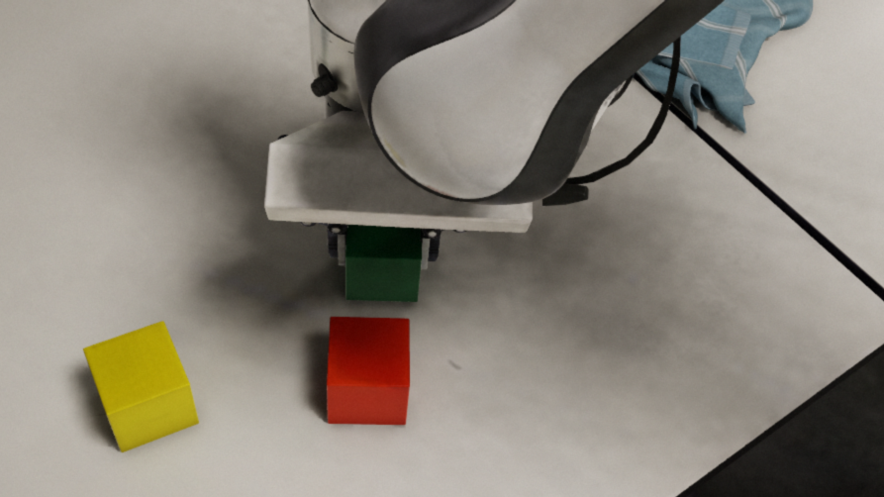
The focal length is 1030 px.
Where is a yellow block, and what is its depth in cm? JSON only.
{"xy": [144, 399], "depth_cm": 59.6}
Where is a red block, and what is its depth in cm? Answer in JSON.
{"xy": [369, 388], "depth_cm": 61.6}
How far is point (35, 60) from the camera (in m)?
0.816
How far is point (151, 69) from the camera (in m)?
0.821
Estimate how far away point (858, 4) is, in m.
0.940
